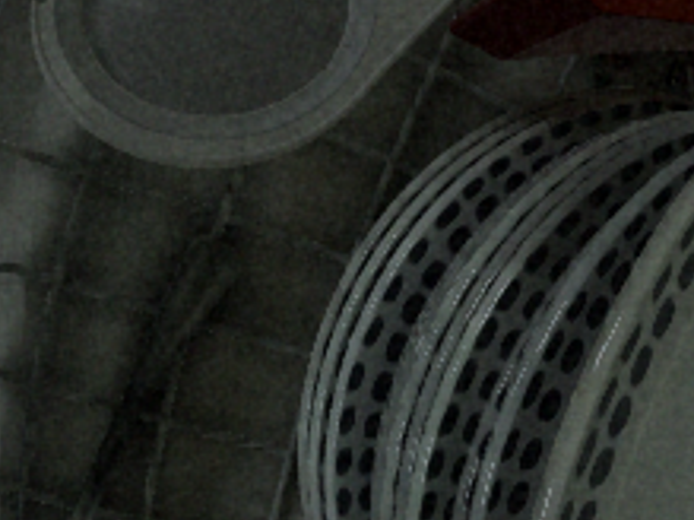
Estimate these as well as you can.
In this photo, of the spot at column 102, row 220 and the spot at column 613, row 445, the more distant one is the spot at column 102, row 220.
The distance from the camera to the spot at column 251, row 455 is 20.0 centimeters.
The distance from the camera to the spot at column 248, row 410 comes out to 19.9 centimeters.
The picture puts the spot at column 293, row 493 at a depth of 20.4 centimeters.
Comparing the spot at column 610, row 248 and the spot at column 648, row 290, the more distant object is the spot at column 610, row 248.
